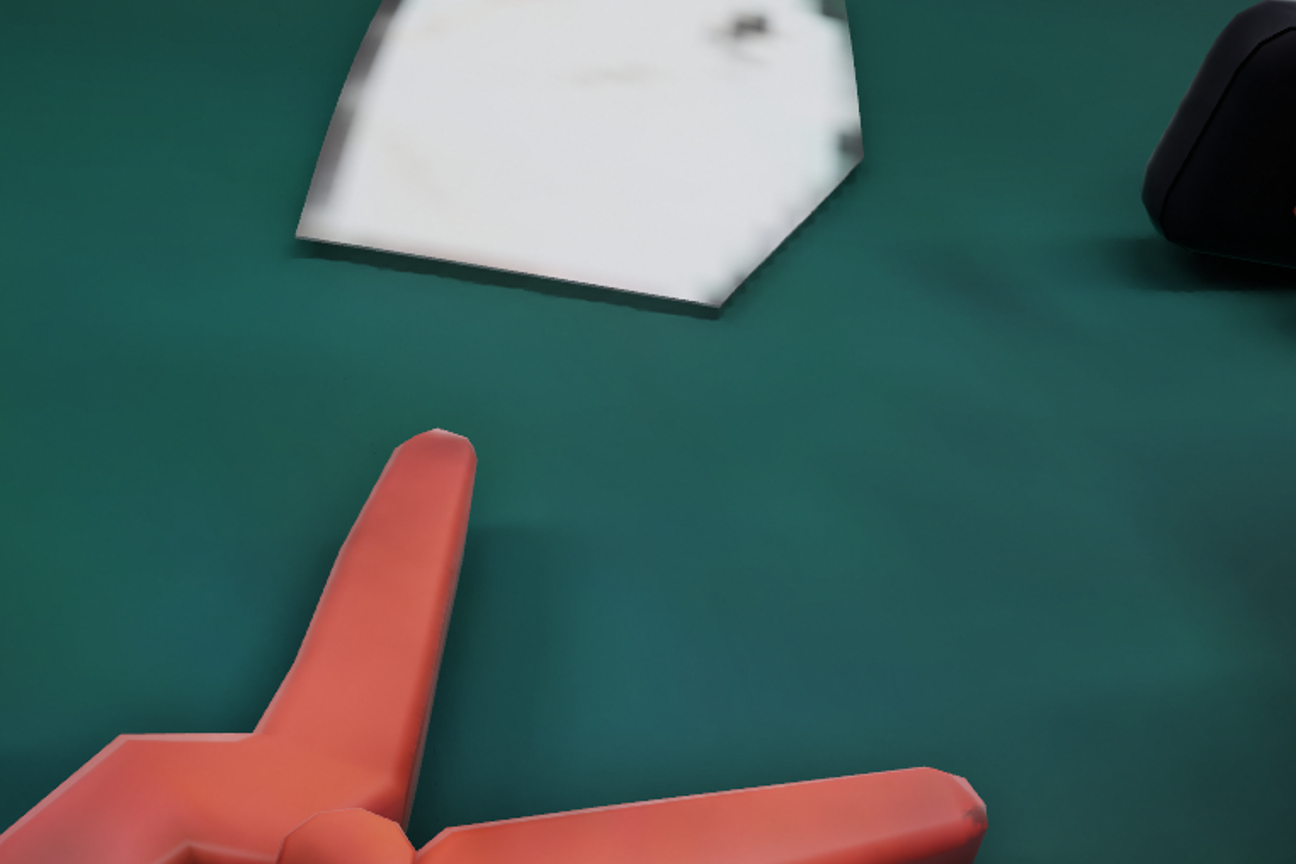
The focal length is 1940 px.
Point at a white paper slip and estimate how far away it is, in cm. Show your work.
Location: (670, 85)
Edge pixels: (349, 72), (862, 160)
Size in pixels = sqrt((862 - 349)^2 + (160 - 72)^2) = 520 px
Real size: about 6.5 cm
Depth = focal length * real size / size in pixels = 1940 * 6.5 / 520 = 24.2 cm
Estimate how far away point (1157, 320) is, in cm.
24.1
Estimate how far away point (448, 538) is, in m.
0.165
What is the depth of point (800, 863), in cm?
14.7
